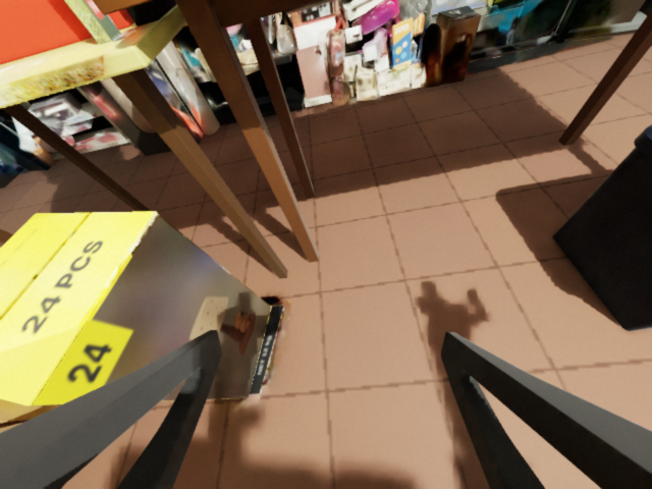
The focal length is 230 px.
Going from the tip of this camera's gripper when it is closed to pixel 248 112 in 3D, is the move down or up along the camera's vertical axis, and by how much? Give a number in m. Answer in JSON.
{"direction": "up", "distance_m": 0.311}

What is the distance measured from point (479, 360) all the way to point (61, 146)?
1.438 meters

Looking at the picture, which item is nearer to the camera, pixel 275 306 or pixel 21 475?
pixel 21 475

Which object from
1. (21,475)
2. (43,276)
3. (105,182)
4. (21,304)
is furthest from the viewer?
(105,182)

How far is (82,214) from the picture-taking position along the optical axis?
1.561 feet

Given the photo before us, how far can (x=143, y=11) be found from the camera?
332 millimetres

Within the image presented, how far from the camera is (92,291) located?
14.00 inches

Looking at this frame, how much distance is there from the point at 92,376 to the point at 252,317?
0.446m

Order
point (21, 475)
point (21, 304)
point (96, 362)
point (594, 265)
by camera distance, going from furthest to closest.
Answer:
point (594, 265), point (21, 304), point (96, 362), point (21, 475)

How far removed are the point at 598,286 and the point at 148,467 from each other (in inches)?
44.10

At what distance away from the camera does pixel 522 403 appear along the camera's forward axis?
0.201ft

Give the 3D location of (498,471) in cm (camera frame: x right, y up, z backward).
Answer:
(5.3, -6.9, -7.0)

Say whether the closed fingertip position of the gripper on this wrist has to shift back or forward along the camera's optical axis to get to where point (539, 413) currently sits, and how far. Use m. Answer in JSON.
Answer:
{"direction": "back", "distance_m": 0.046}

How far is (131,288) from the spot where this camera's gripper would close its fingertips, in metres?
0.446

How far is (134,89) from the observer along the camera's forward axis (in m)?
0.369

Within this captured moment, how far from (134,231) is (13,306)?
0.204m

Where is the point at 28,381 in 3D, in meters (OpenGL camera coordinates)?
(-0.381, -0.175, -0.293)

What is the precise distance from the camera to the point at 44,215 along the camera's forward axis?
0.500 m

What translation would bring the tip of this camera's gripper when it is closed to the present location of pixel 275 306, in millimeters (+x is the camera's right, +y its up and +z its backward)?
(-201, -200, -804)

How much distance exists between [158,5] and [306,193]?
839 mm

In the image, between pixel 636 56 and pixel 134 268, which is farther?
pixel 636 56

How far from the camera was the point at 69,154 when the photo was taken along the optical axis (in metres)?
0.930

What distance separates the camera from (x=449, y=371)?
9.6cm

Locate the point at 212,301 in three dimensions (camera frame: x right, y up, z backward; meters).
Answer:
(-0.290, -0.144, -0.586)

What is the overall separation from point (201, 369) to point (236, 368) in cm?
71.4

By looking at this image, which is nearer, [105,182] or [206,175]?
[206,175]

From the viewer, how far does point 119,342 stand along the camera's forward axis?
0.376 metres
